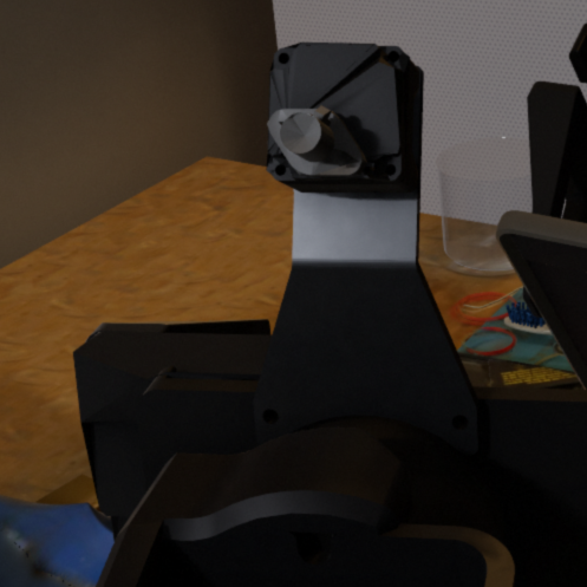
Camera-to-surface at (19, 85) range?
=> 101.8 centimeters
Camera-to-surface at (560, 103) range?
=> 54.7 centimeters
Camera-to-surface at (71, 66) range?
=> 105.3 centimeters
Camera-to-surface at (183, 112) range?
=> 115.4 centimeters
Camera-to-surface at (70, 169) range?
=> 107.0 centimeters
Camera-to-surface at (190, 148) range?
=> 116.8 centimeters
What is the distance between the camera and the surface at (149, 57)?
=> 111.3 centimeters
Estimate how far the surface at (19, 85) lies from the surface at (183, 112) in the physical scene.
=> 16.6 centimeters
